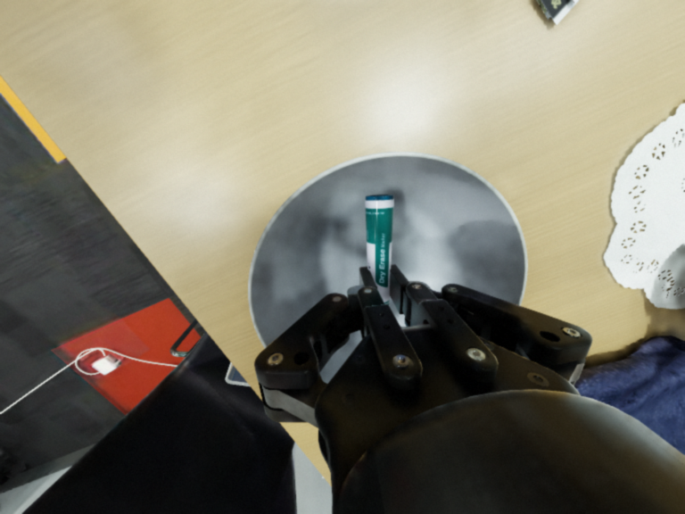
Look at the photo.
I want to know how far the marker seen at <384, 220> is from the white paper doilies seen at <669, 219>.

27 centimetres

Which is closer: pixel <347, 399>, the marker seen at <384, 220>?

pixel <347, 399>

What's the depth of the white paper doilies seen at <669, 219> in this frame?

20 centimetres

